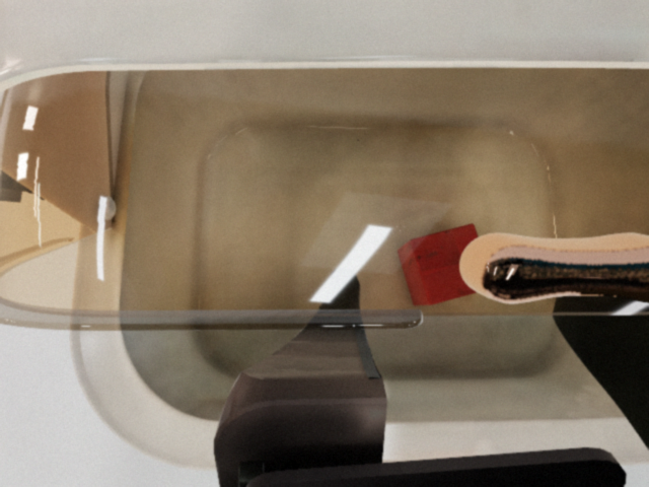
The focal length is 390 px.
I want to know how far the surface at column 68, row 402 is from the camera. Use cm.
The depth is 31 cm.
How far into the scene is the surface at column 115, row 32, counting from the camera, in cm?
It's roughly 8 cm from the lens.
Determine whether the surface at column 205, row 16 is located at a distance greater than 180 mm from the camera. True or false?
False.
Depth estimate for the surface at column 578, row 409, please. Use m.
Around 0.23 m.
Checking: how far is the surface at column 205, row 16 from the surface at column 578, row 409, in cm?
Estimated: 27 cm.
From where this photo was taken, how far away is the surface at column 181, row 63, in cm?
8 cm from the camera.
